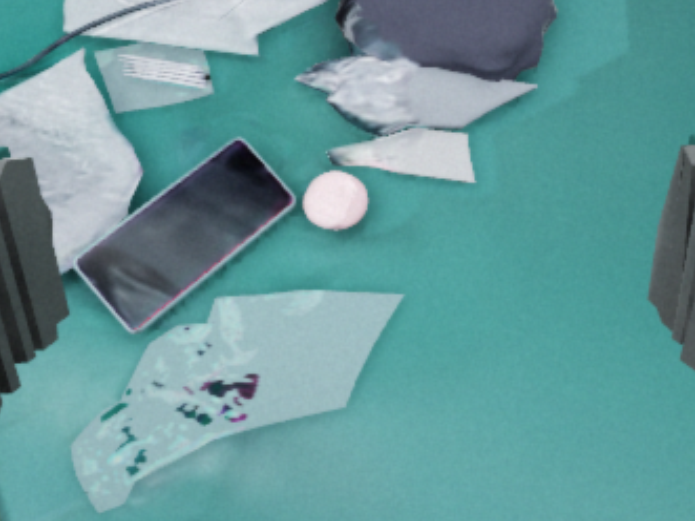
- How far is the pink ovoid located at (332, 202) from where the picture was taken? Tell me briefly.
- Looks like 48.1 centimeters.
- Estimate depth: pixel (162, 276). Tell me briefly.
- Estimated at 47.0 centimeters.
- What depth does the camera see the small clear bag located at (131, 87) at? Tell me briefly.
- Roughly 53.5 centimeters from the viewpoint.
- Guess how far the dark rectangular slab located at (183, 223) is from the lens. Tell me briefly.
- The depth is 47.9 centimeters.
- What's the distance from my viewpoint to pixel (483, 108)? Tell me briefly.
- Maybe 52.5 centimeters.
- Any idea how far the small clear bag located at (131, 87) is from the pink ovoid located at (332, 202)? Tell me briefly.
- I get 21.7 centimeters.
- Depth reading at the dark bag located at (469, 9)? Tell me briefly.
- Close to 51.5 centimeters.
